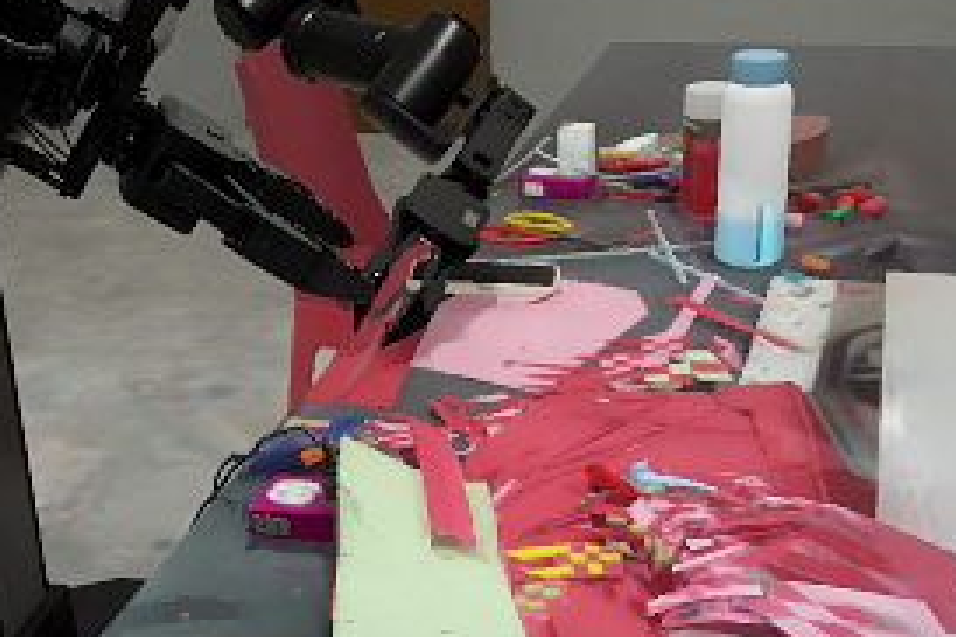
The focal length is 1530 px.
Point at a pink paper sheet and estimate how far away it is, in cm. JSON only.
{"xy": [478, 348], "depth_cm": 155.9}
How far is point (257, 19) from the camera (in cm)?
163.9
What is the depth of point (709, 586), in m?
1.056
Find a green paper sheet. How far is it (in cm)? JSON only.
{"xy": [414, 614], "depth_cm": 106.6}
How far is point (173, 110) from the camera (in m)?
0.896
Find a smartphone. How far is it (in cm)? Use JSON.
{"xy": [520, 274], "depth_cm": 171.3}
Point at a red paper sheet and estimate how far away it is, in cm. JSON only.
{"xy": [376, 379], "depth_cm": 148.4}
